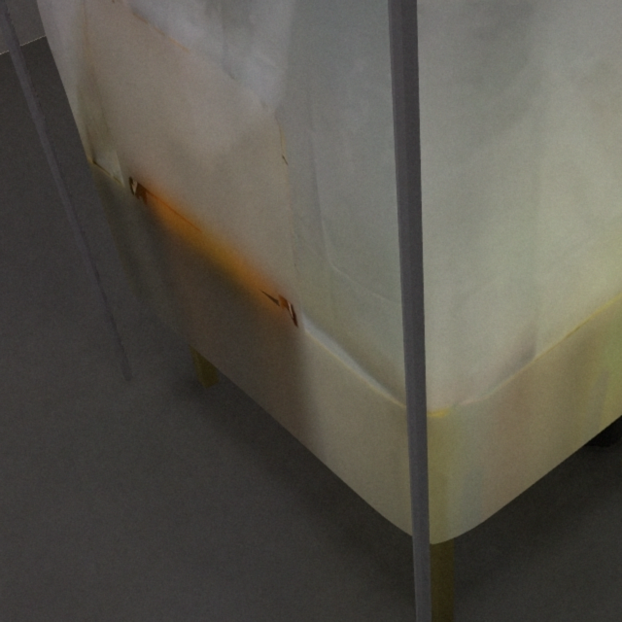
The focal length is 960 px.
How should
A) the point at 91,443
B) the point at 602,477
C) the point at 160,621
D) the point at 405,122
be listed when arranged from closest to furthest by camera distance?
the point at 405,122 → the point at 160,621 → the point at 602,477 → the point at 91,443

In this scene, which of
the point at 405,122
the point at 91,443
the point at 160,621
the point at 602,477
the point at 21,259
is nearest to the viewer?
the point at 405,122

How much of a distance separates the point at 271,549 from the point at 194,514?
0.20 m

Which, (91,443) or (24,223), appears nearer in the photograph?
(91,443)

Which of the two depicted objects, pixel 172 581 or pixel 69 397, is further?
pixel 69 397

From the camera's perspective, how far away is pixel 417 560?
1375 mm

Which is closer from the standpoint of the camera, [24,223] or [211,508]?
[211,508]

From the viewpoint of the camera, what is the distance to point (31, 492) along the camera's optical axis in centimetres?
224.7

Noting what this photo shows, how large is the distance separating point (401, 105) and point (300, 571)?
139.3cm

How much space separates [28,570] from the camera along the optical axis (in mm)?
2097

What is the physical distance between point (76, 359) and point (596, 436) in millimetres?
1331

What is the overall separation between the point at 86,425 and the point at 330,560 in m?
0.73

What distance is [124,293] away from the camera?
106.76 inches

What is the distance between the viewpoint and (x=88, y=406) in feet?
7.94

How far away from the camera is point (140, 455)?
2.29 metres

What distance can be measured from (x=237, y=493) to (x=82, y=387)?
55.3 cm

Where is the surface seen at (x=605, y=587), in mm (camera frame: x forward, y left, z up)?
(1934, -594, -557)

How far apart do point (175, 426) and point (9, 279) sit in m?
0.81

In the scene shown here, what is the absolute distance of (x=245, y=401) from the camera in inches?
93.72

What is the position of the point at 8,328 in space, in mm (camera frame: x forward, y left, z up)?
(2659, 838, -47)

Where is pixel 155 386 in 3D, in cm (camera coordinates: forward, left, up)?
(244.8, 39.8, -19.2)

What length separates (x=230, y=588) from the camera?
6.615ft

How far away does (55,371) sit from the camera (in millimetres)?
2520
